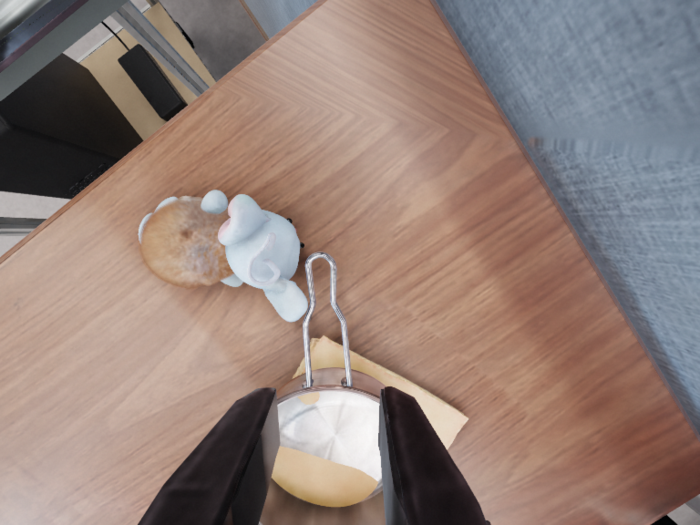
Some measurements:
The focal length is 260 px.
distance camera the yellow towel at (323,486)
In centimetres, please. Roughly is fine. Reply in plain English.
The yellow towel at (323,486) sits 16 cm from the camera.
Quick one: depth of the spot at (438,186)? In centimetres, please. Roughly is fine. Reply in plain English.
Along the camera's viewing axis, the spot at (438,186) is 15 cm out.
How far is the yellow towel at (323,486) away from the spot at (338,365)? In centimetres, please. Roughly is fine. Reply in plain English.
distance from the yellow towel at (323,486) to the spot at (338,365) is roughly 7 cm
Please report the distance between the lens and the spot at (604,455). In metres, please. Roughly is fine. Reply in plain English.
The spot at (604,455) lies at roughly 0.17 m from the camera.
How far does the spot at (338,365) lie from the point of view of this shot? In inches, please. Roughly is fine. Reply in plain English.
The spot at (338,365) is at a depth of 6 in.
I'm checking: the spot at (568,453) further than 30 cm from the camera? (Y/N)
N
